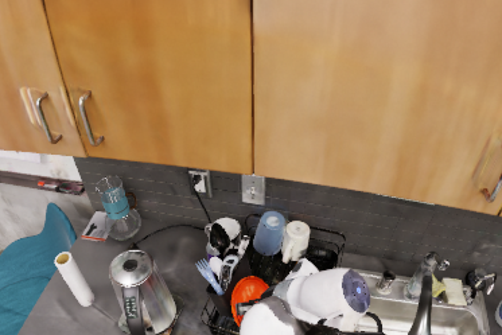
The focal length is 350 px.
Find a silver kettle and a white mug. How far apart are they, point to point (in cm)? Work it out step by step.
Silver kettle: pixel (131, 268), depth ≈ 79.2 cm
White mug: pixel (290, 246), depth ≈ 97.3 cm
Difference in the image plane ≈ 39.8 cm
Depth difference = 97.3 - 79.2 = 18.1 cm
Total distance = √(difference in the image plane² + depth difference²) = √(39.8² + 18.1²) = 43.7 cm
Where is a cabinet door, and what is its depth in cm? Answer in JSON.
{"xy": [10, 88], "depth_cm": 57.9}
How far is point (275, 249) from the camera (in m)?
1.034
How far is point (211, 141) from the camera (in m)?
0.570
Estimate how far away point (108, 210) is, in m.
1.092
